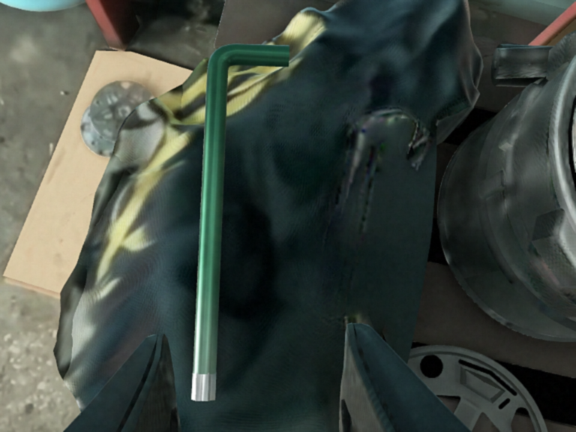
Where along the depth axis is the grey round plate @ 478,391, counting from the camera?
Approx. 263 mm

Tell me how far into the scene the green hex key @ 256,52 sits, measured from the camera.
Approx. 222 mm

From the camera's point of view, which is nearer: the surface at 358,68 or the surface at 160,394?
The surface at 160,394

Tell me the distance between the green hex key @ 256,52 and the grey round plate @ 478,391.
Approx. 178 mm

